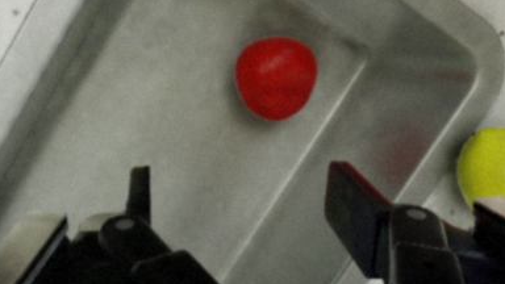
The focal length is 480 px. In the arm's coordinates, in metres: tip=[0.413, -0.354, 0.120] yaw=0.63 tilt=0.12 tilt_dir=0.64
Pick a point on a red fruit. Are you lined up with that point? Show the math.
Red fruit: pixel (262, 78)
Spot straight below the gripper: (190, 110)
Gap right in the image ≈ 0.029 m
Gap up in the image ≈ 0.023 m
Image right, in the arm's axes = (cos(yaw), sin(yaw)) = (cos(0.63), sin(0.63)) = (0.808, 0.589)
Image up, in the arm's axes = (-sin(yaw), cos(yaw)) = (-0.589, 0.808)
Move = gap right × image right + gap up × image up = 0.029 × (0.808, 0.589) + 0.023 × (-0.589, 0.808) = (0.010, 0.036) m
Goal = tip + move = (0.413, -0.354) + (0.010, 0.036) = (0.423, -0.318) m
Distance to move = √(0.010² + 0.036²) = 0.037 m
Lined up (within 0.02 m)? 0.037 ≥ 0.02, so no
